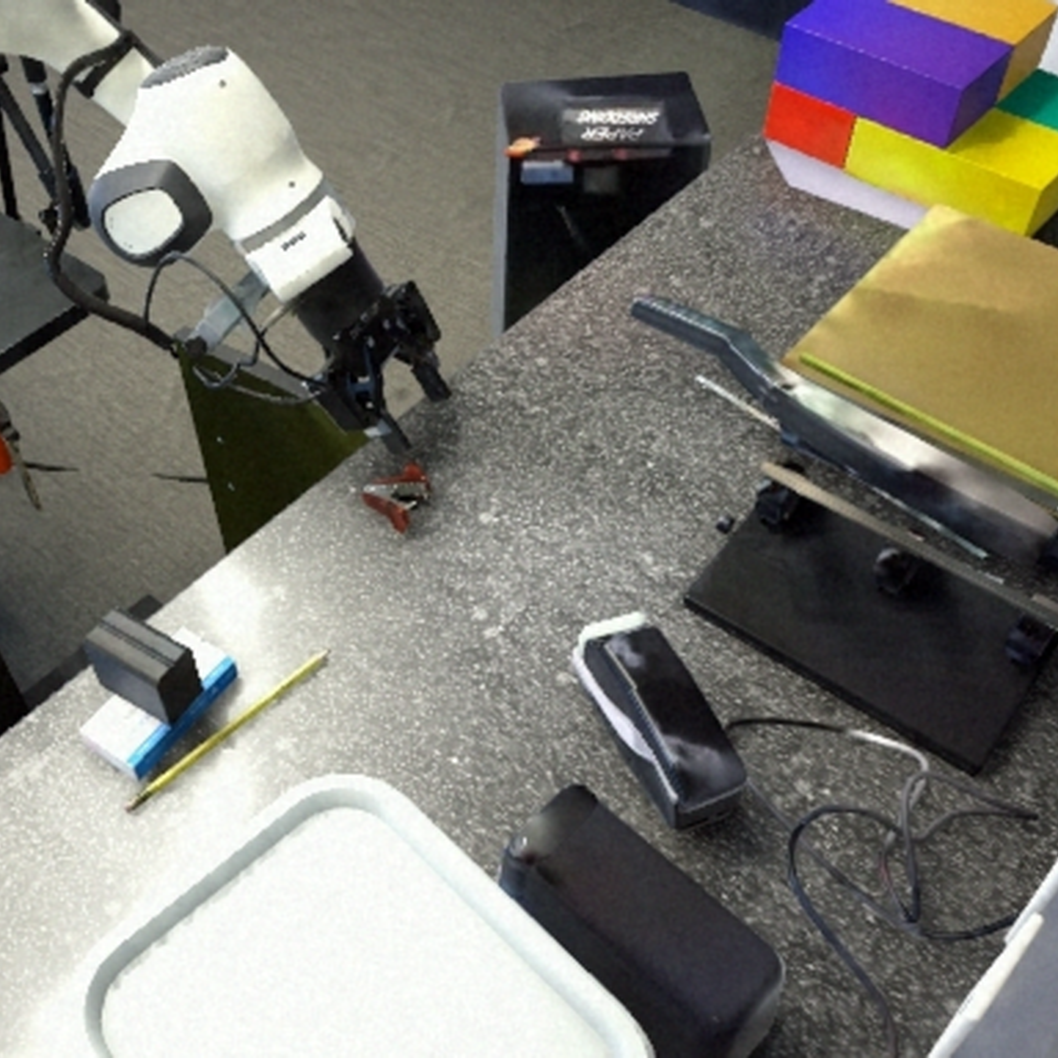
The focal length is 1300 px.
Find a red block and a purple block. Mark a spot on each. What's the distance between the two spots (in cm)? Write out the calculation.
Red block: at (811, 130), depth ~ 133.1 cm
Purple block: at (932, 67), depth ~ 121.2 cm
Gap in the image plane ~ 7.7 cm
Depth gap = 133.1 - 121.2 = 11.9 cm
Total distance = sqrt(gap in the image plane**2 + depth gap**2) = sqrt(7.7**2 + 11.9**2) = 14.2 cm
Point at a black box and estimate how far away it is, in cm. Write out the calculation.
Pixel: (152, 684)
Edges: (88, 632), (198, 698)
Span in the image = sqrt((198 - 88)**2 + (698 - 632)**2) = 128 px
Actual span ~ 9.3 cm
Depth = focal length * actual span / span in the image = 1300 * 9.3 / 128 = 94.5 cm
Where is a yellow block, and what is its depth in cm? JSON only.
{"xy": [993, 180], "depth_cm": 121.8}
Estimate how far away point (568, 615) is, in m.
1.003
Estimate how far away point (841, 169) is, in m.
1.333
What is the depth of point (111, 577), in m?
2.166
